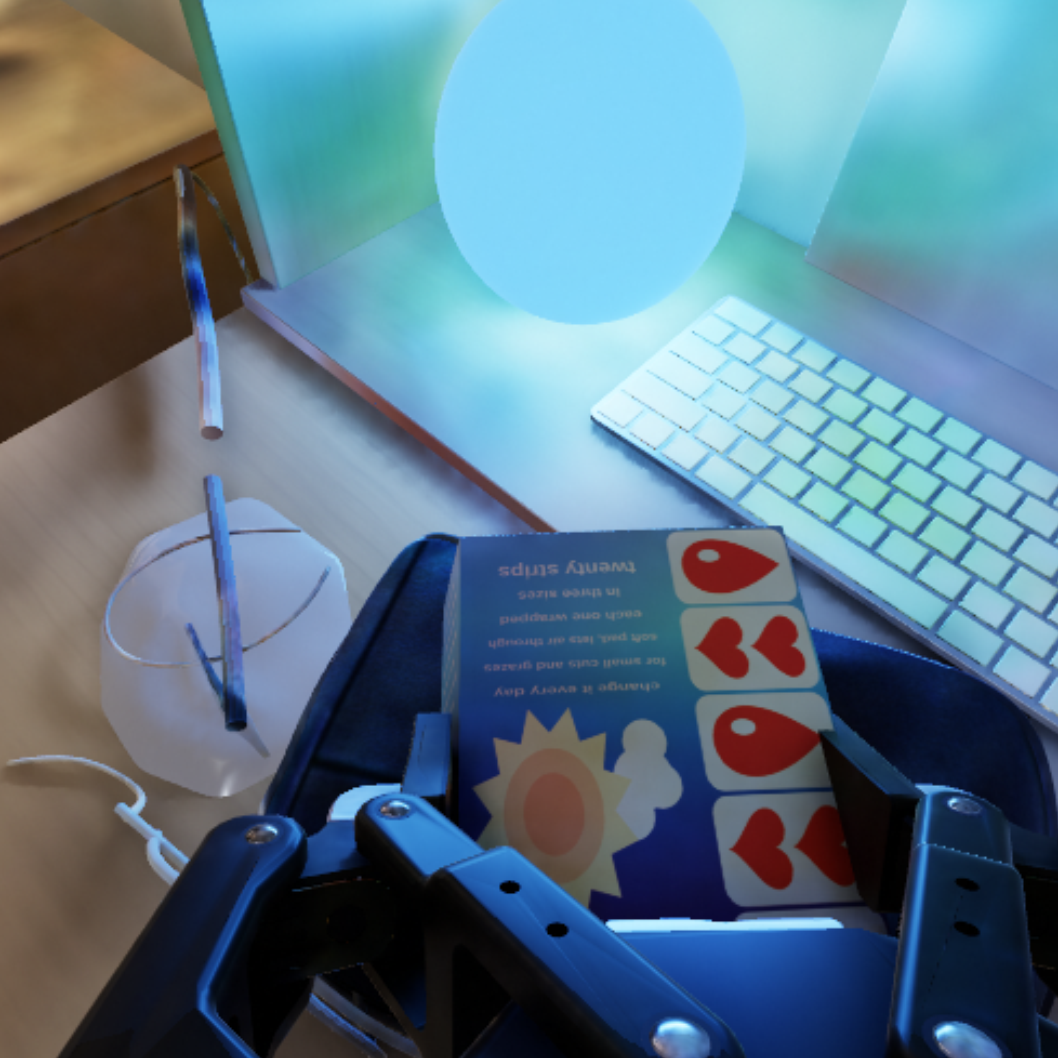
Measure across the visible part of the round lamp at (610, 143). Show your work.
Real size ≈ 13.2 cm
Edges: (435, 143), (746, 143)
Size in the image = 746 - 435 = 311 px
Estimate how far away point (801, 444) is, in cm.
35.4
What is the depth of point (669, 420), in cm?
36.4
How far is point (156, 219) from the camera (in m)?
0.62
